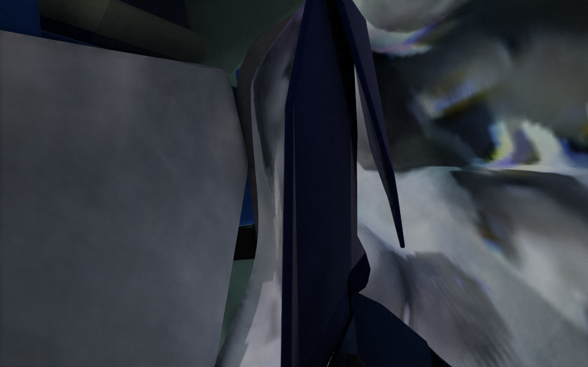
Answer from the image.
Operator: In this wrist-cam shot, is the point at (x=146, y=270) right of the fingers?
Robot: no
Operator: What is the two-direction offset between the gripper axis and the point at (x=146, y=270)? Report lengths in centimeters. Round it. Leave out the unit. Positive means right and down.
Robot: -14, 6
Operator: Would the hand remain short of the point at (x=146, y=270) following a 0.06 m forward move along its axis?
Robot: yes
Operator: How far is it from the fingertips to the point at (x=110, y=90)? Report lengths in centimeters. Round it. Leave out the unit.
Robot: 28
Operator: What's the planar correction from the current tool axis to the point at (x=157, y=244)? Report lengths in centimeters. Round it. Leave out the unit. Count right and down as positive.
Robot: -14, 5
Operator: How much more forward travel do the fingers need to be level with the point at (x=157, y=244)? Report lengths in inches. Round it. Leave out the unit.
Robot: 7
